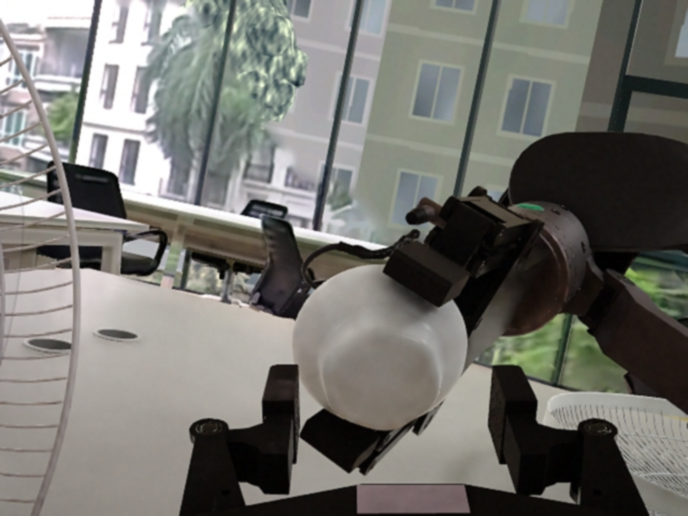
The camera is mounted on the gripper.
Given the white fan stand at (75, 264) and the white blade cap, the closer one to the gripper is the white blade cap.
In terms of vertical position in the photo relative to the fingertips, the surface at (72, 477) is further down.
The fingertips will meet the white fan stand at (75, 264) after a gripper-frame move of 136mm left, 27mm down and 158mm forward.
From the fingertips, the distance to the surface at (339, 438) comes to 33mm.
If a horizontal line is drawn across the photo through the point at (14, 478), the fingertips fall above it.
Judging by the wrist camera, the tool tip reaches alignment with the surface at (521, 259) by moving up.
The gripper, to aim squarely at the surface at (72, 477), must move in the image down.
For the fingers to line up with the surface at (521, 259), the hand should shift 46mm right.
